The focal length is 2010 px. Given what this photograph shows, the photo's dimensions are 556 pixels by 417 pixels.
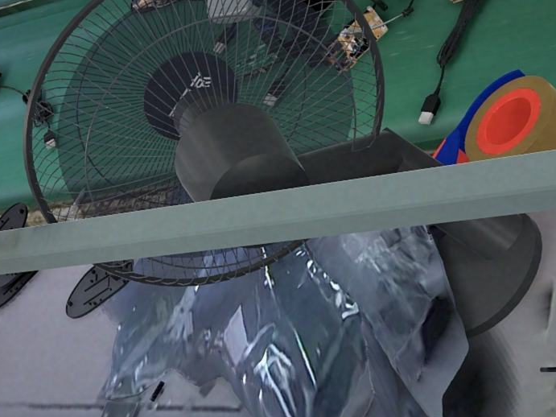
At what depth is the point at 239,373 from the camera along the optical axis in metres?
2.060

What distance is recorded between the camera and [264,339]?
2050 mm

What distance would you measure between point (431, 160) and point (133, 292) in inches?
22.01

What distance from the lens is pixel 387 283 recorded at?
6.474ft

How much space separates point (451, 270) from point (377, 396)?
15.0 cm

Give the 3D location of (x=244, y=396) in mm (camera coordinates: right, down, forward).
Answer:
(-35, 192, 2057)

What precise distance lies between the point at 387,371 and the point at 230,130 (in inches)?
13.05

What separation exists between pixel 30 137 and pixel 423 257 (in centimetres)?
42.4

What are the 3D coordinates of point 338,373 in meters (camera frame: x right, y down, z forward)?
(0.058, 0.159, 1.933)

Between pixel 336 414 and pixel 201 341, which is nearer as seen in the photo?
pixel 336 414

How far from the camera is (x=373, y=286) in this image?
1.986 m

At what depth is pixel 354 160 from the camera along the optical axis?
6.068ft

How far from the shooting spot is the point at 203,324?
2.196 metres

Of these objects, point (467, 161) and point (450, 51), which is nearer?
point (467, 161)

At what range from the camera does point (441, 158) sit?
1.958 m

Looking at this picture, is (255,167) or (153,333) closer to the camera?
(255,167)

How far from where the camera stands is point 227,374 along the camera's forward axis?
2.120 m
